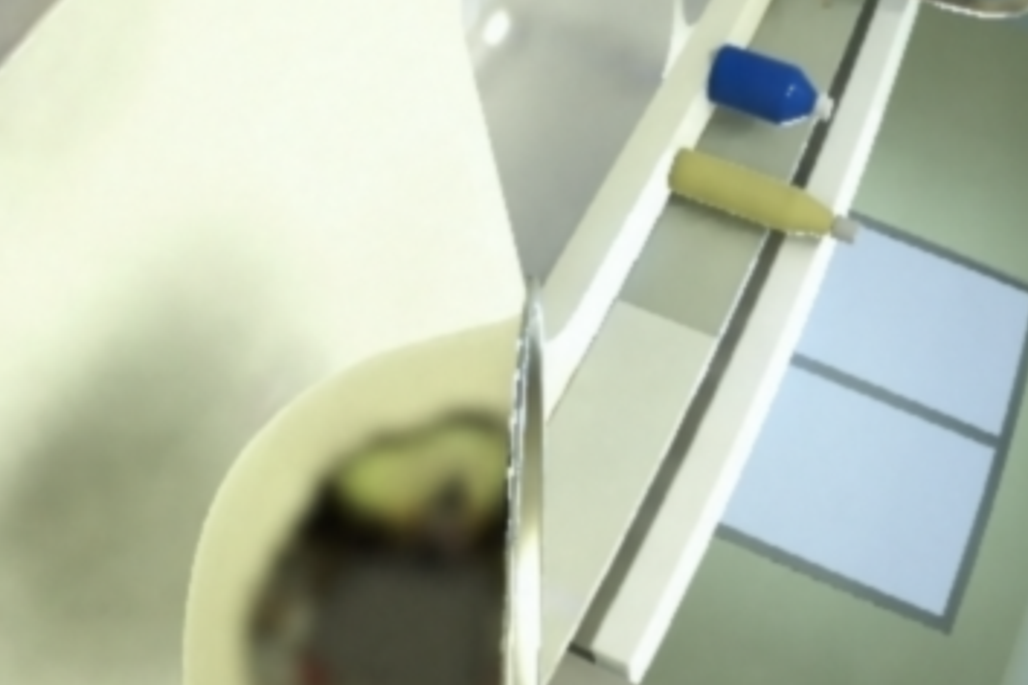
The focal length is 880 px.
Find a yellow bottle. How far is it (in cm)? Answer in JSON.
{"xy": [759, 190], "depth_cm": 83.7}
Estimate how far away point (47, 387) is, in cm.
25.8
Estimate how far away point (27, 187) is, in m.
0.223
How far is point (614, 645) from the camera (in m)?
0.700
